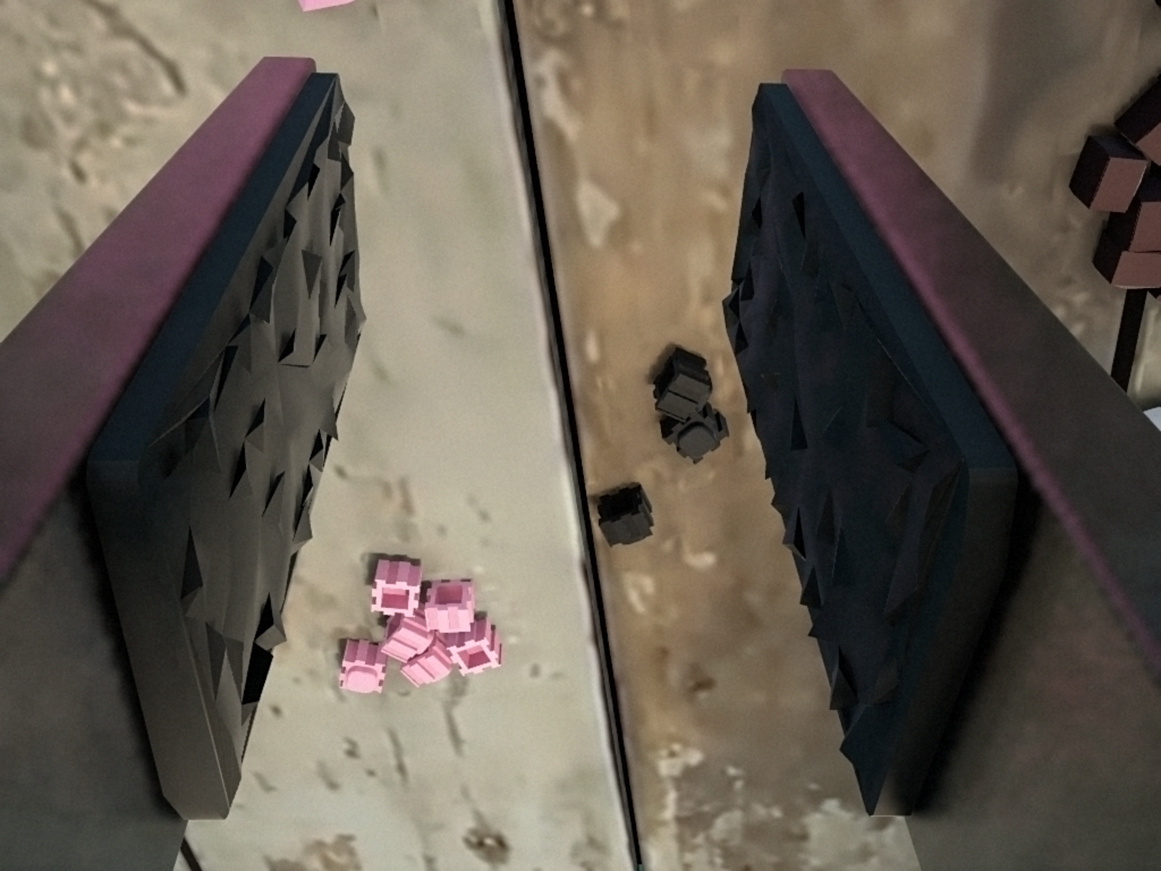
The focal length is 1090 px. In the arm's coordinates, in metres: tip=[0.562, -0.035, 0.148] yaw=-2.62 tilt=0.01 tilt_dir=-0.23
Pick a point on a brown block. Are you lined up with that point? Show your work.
Brown block: at (1108, 258)
Spot straight below the gripper: (549, 21)
Error right in the picture ~ 0.081 m
Error up in the picture ~ -0.029 m
Picture right, in the arm's axes = (cos(yaw), sin(yaw)) = (cos(-2.62), sin(-2.62)) = (-0.867, -0.498)
Picture up, in the arm's axes = (-sin(yaw), cos(yaw)) = (0.498, -0.867)
Move = error right * picture right + error up * picture up = 0.081 * (-0.867, -0.498) + (-0.029) * (0.498, -0.867) = (-0.085, -0.015) m
Target = tip + move = (0.562, -0.035) + (-0.085, -0.015) = (0.477, -0.050) m
Length of the move = sqrt((-0.085)**2 + (-0.015)**2) = 0.086 m
Lined up (within 0.02 m)? 0.086 >= 0.02, so no
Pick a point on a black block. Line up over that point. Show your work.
Black block: at (692, 380)
Spot straight below the gripper: (549, 21)
Error right in the picture ~ 0.022 m
Error up in the picture ~ -0.050 m
Picture right, in the arm's axes = (cos(yaw), sin(yaw)) = (cos(-2.62), sin(-2.62)) = (-0.867, -0.498)
Picture up, in the arm's axes = (-sin(yaw), cos(yaw)) = (0.498, -0.867)
Move = error right * picture right + error up * picture up = 0.022 * (-0.867, -0.498) + (-0.050) * (0.498, -0.867) = (-0.044, 0.032) m
Target = tip + move = (0.562, -0.035) + (-0.044, 0.032) = (0.518, -0.003) m
Length of the move = sqrt((-0.044)**2 + 0.032**2) = 0.054 m
Lined up to begin with (within 0.02 m)? 0.054 >= 0.02, so no
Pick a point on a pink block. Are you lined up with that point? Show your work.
Pink block: at (452, 617)
Spot straight below the gripper: (549, 21)
Error right in the picture ~ -0.015 m
Error up in the picture ~ -0.100 m
Picture right, in the arm's axes = (cos(yaw), sin(yaw)) = (cos(-2.62), sin(-2.62)) = (-0.867, -0.498)
Picture up, in the arm's axes = (-sin(yaw), cos(yaw)) = (0.498, -0.867)
Move = error right * picture right + error up * picture up = -0.015 * (-0.867, -0.498) + (-0.100) * (0.498, -0.867) = (-0.037, 0.094) m
Target = tip + move = (0.562, -0.035) + (-0.037, 0.094) = (0.525, 0.059) m
Length of the move = sqrt((-0.037)**2 + 0.094**2) = 0.101 m
Lined up (within 0.02 m)? 0.101 >= 0.02, so no
